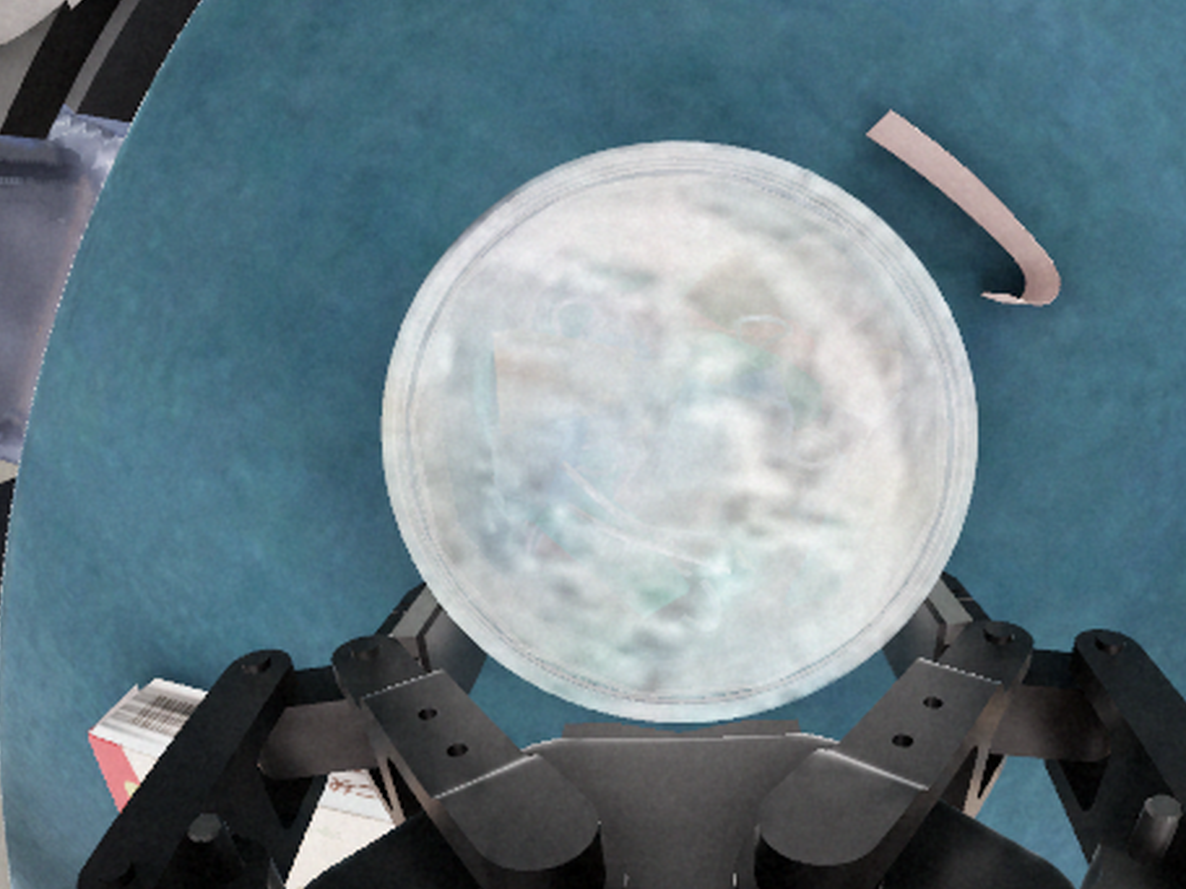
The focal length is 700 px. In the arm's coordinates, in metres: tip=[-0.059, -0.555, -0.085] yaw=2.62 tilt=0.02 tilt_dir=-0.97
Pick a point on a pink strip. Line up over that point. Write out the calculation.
Pink strip: at (1041, 266)
Going straight down, the gripper lands at: (683, 561)
Gap right in the image: about 0.090 m
Gap up in the image: about 0.071 m
Image right, in the arm's axes = (cos(yaw), sin(yaw)) = (cos(2.62), sin(2.62)) = (-0.867, 0.498)
Image up, in the arm's axes = (-sin(yaw), cos(yaw)) = (-0.498, -0.867)
Move = gap right * image right + gap up * image up = 0.090 * (-0.867, 0.498) + 0.071 * (-0.498, -0.867) = (-0.113, -0.017) m
Goal = tip + move = (-0.059, -0.555) + (-0.113, -0.017) = (-0.172, -0.572) m
Distance to move = sqrt((-0.113)^2 + (-0.017)^2) = 0.114 m
Lined up before moving (within 0.02 m)? 0.114 >= 0.02, so no
